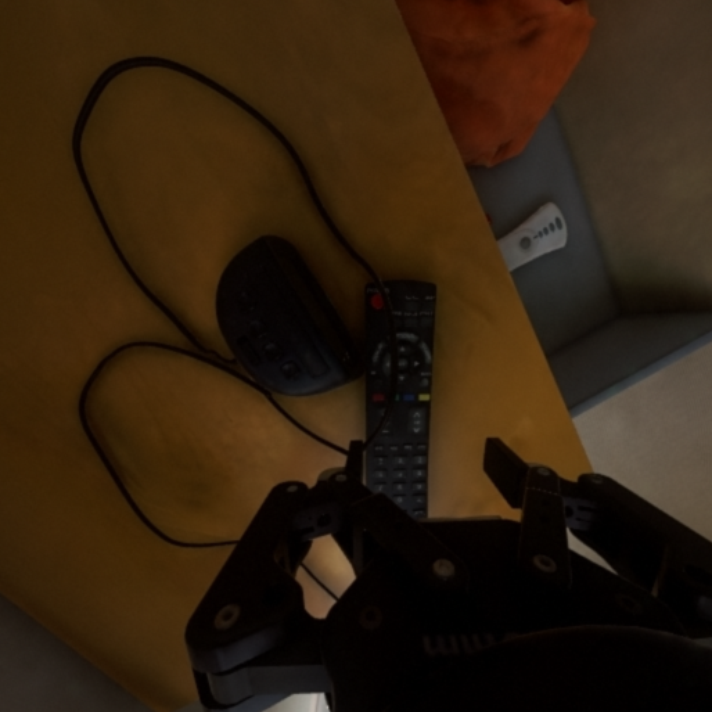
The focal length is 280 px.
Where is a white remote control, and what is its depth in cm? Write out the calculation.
Location: (553, 227)
Edge pixels: (525, 220), (541, 254)
Apparent span = sqrt((541 - 525)**2 + (254 - 220)**2) = 38 px
Real span ~ 5.0 cm
Distance from the camera = focal length * real span / apparent span = 280 * 5.0 / 38 = 36.8 cm
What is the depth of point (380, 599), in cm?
6.7
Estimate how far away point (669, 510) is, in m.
1.20
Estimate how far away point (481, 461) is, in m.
0.24
